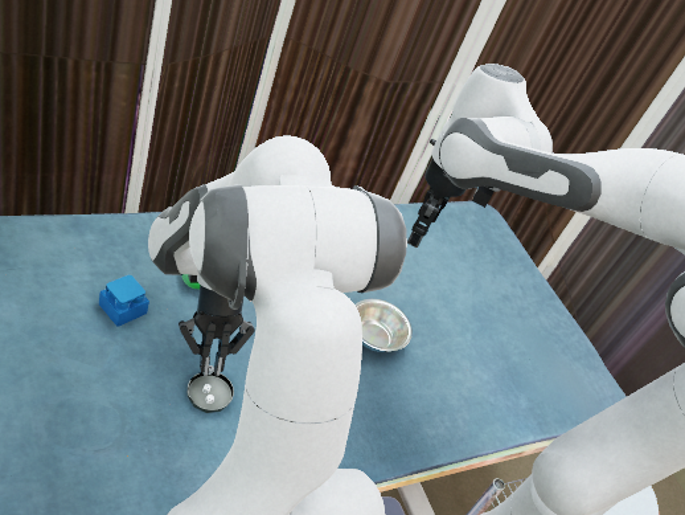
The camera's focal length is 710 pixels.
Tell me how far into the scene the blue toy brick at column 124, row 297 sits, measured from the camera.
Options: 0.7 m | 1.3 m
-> 1.3 m
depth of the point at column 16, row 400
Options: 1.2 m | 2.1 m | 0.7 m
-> 1.2 m
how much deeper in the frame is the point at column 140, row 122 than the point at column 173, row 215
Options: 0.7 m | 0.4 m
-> 0.7 m
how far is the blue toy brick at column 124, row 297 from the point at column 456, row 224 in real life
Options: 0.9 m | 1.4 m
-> 0.9 m
